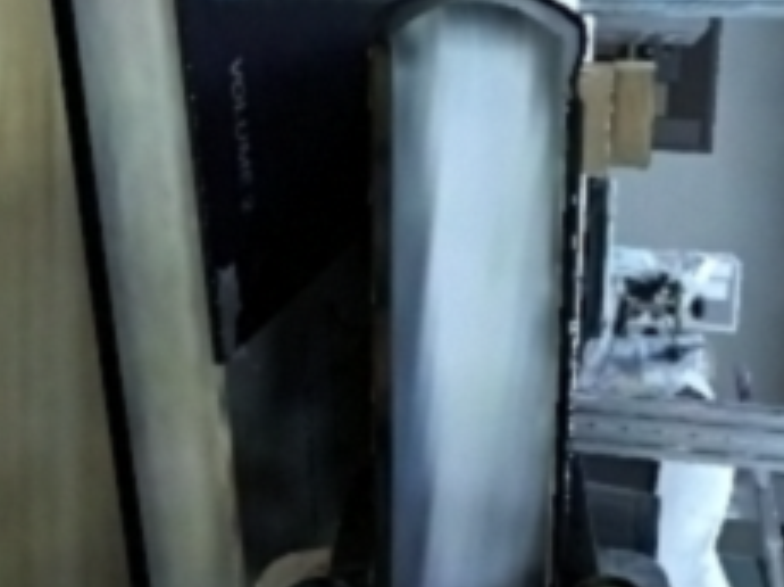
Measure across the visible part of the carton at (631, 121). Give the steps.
True size ≈ 19.5 cm
Edges: (629, 166), (634, 62)
Size in the image = √((634 − 629)² + (166 − 62)²) = 104 px
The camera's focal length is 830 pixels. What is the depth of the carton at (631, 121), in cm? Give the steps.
Depth = focal length × true size / size in the image = 830 × 19.5 / 104 = 155.6 cm
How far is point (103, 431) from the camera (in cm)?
19.0
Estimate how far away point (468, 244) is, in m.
0.126
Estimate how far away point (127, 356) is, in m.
0.189
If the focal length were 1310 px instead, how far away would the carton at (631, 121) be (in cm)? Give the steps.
Depth = focal length × true size / size in the image = 1310 × 19.5 / 104 = 245.6 cm
